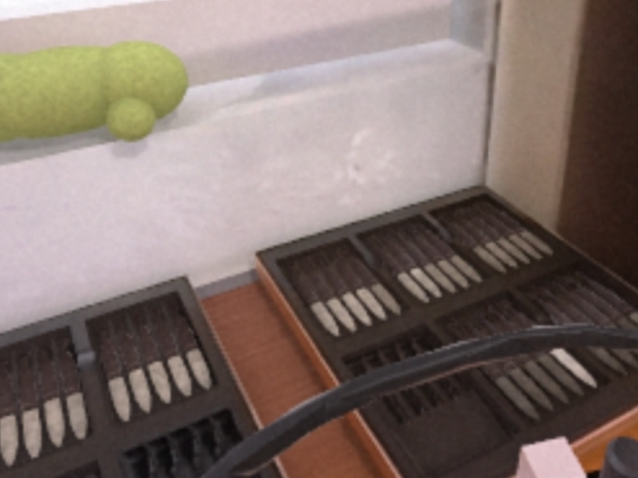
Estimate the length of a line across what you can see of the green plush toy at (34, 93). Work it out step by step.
True size: about 5.4 cm
Edges: (33, 52), (36, 139)
Size in pixels = sqrt((36 - 33)^2 + (139 - 52)^2) = 87 px
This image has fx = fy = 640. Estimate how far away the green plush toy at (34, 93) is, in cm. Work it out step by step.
Depth = focal length * true size / size in pixels = 640 * 5.4 / 87 = 39.7 cm
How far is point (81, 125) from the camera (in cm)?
40.6
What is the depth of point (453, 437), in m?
0.358
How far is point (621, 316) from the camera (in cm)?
43.7
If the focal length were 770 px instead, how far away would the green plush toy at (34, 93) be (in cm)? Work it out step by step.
Depth = focal length * true size / size in pixels = 770 * 5.4 / 87 = 47.8 cm
